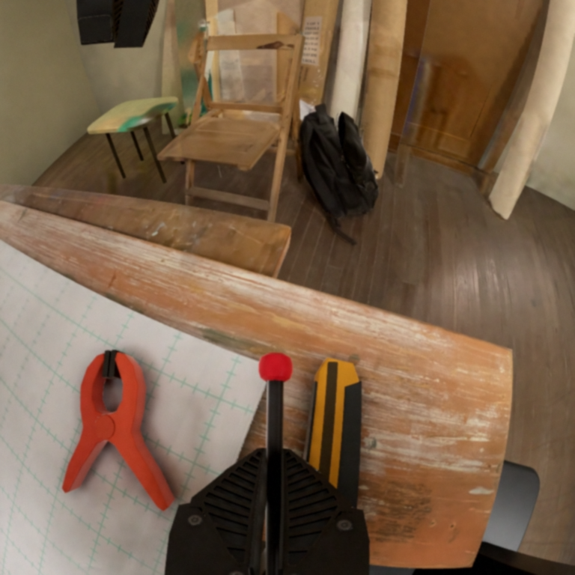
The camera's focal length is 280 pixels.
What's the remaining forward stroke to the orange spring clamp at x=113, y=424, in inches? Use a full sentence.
For the fingertips to be even with the orange spring clamp at x=113, y=424, the arm must advance 1.2 inches.
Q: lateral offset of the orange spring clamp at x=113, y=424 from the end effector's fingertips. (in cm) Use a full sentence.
The sideways correction needed to align the end effector with the orange spring clamp at x=113, y=424 is 10.9 centimetres to the left.
